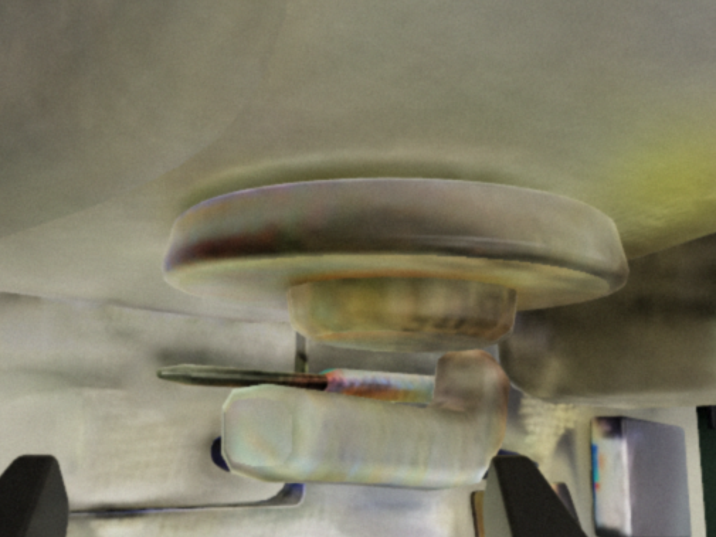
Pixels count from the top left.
point 213,396 range from camera ... 24cm
distance point 143,421 to point 213,396 ... 2cm
point 345,133 depth value ... 11cm
